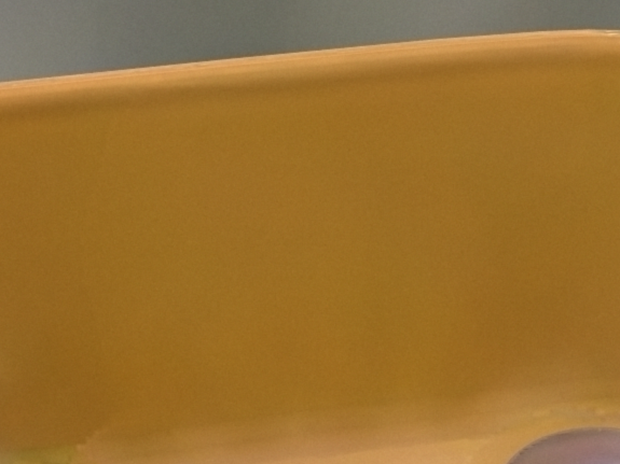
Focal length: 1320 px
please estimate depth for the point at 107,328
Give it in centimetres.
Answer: 19.2
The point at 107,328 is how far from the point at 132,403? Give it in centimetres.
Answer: 1.3
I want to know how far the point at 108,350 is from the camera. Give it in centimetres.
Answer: 19.3
